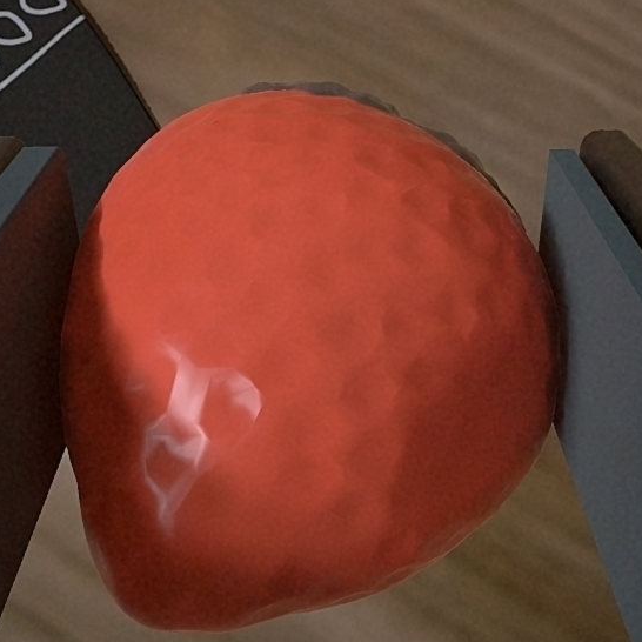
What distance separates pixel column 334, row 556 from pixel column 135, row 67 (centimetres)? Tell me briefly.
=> Roughly 14.9 centimeters.
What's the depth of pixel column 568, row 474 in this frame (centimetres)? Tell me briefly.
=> Roughly 16.4 centimeters.
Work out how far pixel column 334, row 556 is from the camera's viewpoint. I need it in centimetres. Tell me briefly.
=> Roughly 5.8 centimeters.
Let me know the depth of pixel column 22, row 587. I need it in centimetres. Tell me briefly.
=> Approximately 18.5 centimeters.
